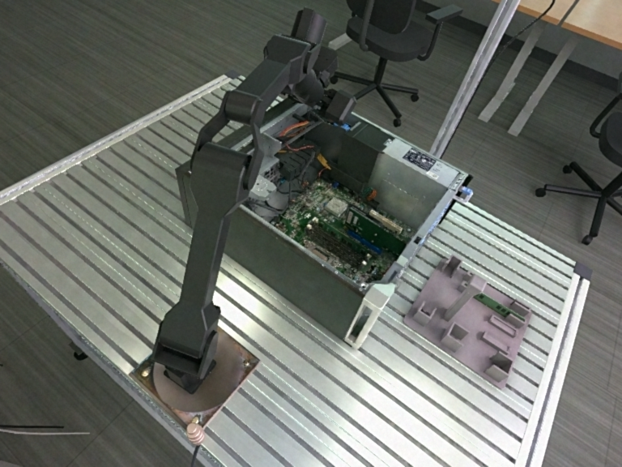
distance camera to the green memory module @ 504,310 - 80.6 centimetres
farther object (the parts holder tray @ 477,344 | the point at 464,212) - The point at 464,212
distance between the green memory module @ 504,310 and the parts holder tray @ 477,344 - 10.0 centimetres
